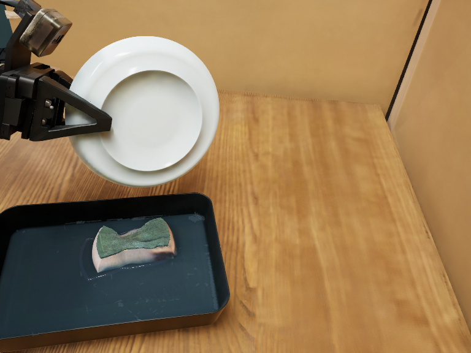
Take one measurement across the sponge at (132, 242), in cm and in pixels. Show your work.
Actual size ≈ 10.1 cm
Edges: (92, 250), (173, 235)
Apparent size = √((173 − 92)² + (250 − 235)²) = 82 px
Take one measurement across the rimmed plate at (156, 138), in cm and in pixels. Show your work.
Actual size ≈ 17.5 cm
Edges: (142, 187), (146, 36)
Apparent size = √((146 − 142)² + (187 − 36)²) = 151 px
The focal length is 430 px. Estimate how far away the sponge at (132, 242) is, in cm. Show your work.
Distance from the camera = focal length × actual size ÷ apparent size = 430 × 10.1 ÷ 82 = 53.0 cm
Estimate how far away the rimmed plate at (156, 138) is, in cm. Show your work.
Distance from the camera = focal length × actual size ÷ apparent size = 430 × 17.5 ÷ 151 = 49.8 cm
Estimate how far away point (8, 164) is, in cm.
67.0
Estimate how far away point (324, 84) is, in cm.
86.6
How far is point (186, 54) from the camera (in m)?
0.484
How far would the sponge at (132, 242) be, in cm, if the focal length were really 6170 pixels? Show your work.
Distance from the camera = focal length × actual size ÷ apparent size = 6170 × 10.1 ÷ 82 = 760.0 cm
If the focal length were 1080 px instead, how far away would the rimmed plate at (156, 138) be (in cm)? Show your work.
Distance from the camera = focal length × actual size ÷ apparent size = 1080 × 17.5 ÷ 151 = 125.2 cm
